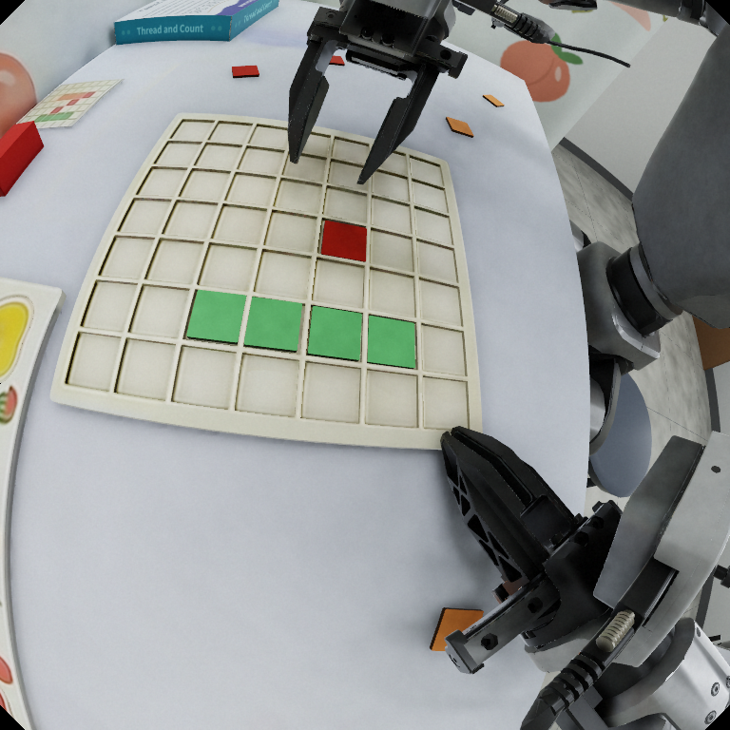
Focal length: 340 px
Taking depth into account, what's the distance between the grid board @ <218, 217> and point <408, 212>?
Answer:
The distance is about 0.117 m.
How far into the scene is the grid board @ <218, 217>, counting from the camera?
Answer:
Roughly 0.165 m from the viewpoint.
When you look at this picture and think about how far things are from the camera, which would you say is nearer, the small pattern card @ <71, 113> or point <147, 44>?
Answer:
the small pattern card @ <71, 113>
0.99 m: is point <624, 419> farther than that from the camera? Answer yes or no.
Answer:
No.
